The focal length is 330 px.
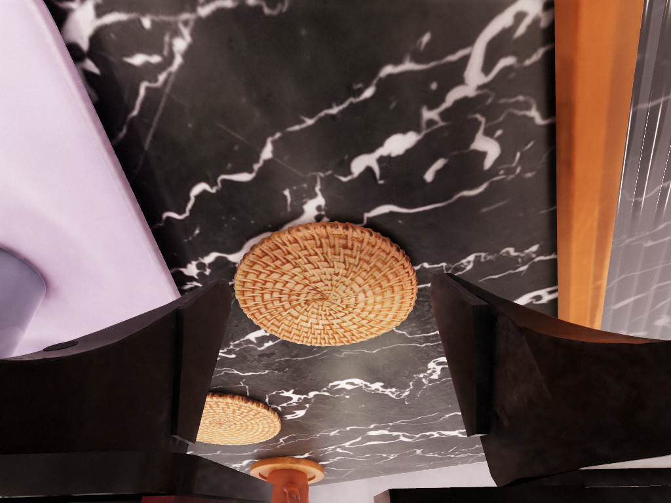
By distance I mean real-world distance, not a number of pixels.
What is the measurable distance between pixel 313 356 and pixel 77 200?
16.6cm

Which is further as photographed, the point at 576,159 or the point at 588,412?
the point at 576,159

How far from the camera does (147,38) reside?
10.8cm

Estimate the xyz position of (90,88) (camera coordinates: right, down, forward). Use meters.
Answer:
(-0.087, -0.058, 0.119)

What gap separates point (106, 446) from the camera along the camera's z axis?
3.07 inches

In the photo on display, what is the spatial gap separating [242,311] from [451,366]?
0.413 ft

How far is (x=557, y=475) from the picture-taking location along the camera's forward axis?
0.252 ft

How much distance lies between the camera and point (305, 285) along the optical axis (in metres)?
0.18

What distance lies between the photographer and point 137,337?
3.49 inches

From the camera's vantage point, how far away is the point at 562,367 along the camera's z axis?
0.07 metres

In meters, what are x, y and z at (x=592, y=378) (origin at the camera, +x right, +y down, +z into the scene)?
(0.049, 0.024, 0.064)

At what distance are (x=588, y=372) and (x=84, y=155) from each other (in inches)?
6.86

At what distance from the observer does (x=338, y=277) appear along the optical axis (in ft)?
0.57

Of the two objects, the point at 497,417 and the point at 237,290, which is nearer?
the point at 497,417

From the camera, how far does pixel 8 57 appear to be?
10.9cm

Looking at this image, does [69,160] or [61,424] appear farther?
[69,160]

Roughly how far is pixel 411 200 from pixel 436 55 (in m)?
0.06
